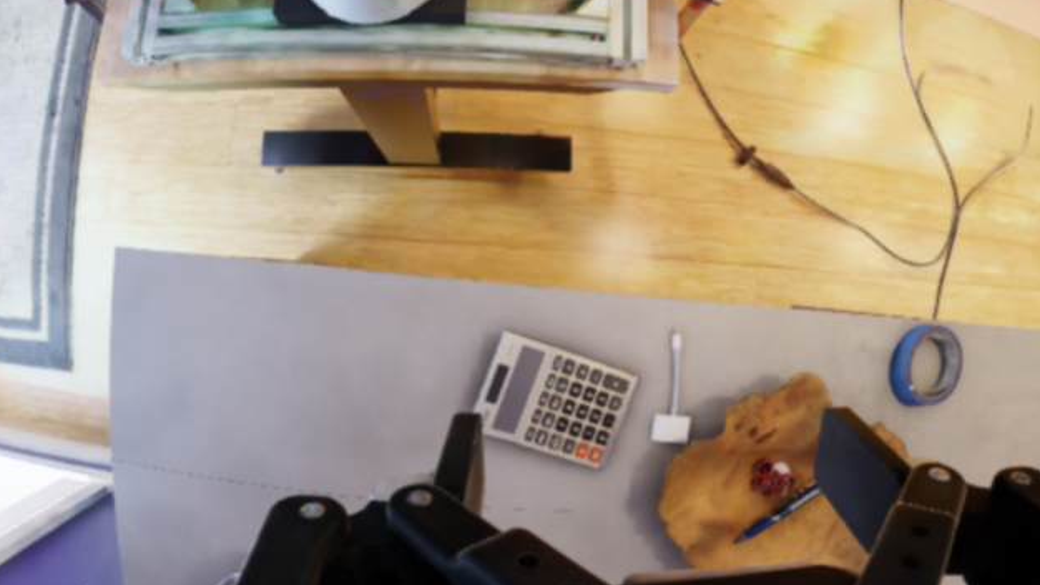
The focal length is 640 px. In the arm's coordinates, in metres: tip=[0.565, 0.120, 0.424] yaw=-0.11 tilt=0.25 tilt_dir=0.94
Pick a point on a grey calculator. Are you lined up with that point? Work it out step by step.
Grey calculator: pixel (565, 409)
Where the gripper would land: (512, 313)
Error right in the image ≈ 0.048 m
Error up in the image ≈ -0.090 m
Image right, in the arm's axes = (cos(yaw), sin(yaw)) = (cos(-0.11), sin(-0.11)) = (0.994, -0.110)
Image up, in the arm's axes = (-sin(yaw), cos(yaw)) = (0.110, 0.994)
Move = error right × image right + error up × image up = 0.048 × (0.994, -0.110) + (-0.090) × (0.110, 0.994) = (0.038, -0.095) m
Target = tip + move = (0.565, 0.120) + (0.038, -0.095) = (0.603, 0.025) m
Distance to move = √(0.038² + (-0.095)²) = 0.102 m
Lined up (within 0.02 m)? 0.102 ≥ 0.02, so no
